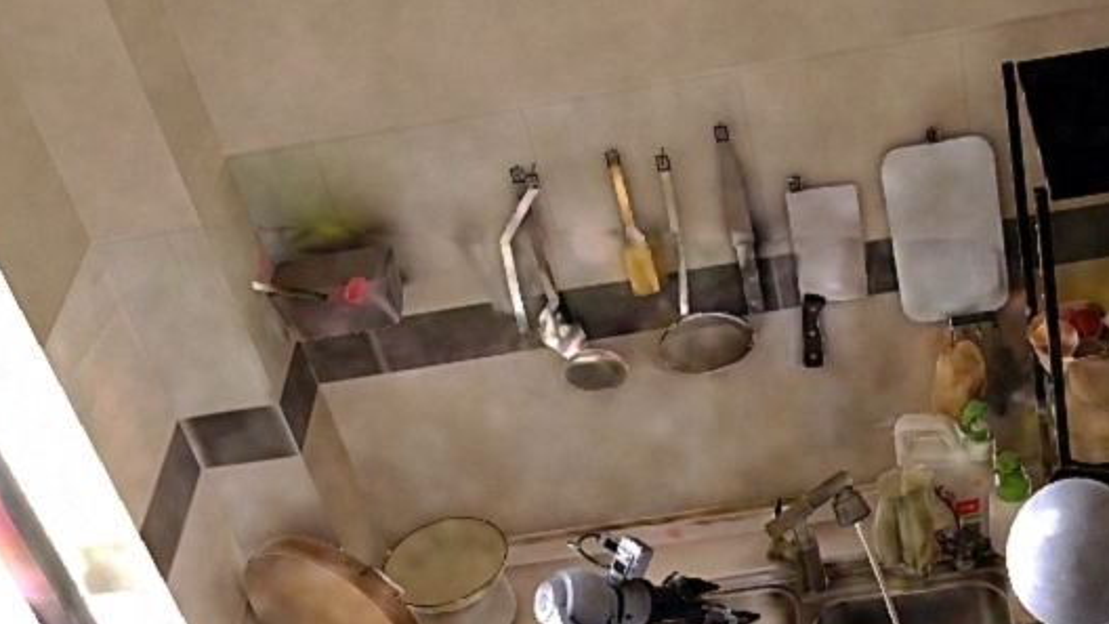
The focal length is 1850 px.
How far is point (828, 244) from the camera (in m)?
2.670
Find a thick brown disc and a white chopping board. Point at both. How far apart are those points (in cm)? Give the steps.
Thick brown disc: pixel (293, 597), depth ≈ 277.3 cm
White chopping board: pixel (971, 257), depth ≈ 267.6 cm
Difference across the image ≈ 111.8 cm
Depth difference = 277.3 − 267.6 = 9.7 cm
Distance = √(difference across the image² + depth difference²) = √(111.8² + 9.7²) = 112.2 cm
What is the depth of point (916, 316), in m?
2.738
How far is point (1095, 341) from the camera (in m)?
2.632
